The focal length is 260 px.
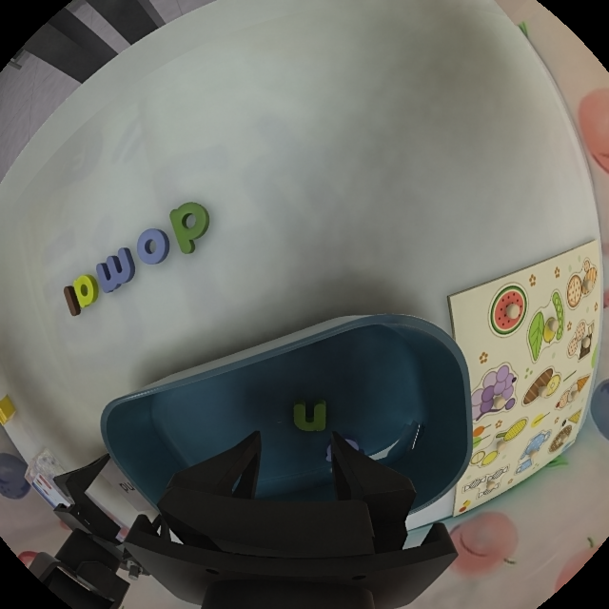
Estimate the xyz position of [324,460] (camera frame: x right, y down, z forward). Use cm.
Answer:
(1.7, 13.0, 19.4)

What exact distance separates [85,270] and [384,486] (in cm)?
25.2

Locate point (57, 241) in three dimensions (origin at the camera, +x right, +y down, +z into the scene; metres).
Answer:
(-0.230, -0.059, 0.164)

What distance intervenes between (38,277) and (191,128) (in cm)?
21.7

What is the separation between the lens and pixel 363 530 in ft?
0.183

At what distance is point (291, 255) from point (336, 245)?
2.9cm

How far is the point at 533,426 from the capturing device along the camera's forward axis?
0.620ft

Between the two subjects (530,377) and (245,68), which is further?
(530,377)

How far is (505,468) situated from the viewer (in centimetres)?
20.1

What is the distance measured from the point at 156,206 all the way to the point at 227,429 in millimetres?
178

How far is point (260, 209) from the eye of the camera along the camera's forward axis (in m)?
0.160

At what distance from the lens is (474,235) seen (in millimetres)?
160

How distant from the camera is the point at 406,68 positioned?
134 mm

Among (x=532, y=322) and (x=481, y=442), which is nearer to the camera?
(x=532, y=322)

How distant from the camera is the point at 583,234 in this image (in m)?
0.153

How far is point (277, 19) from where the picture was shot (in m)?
0.125
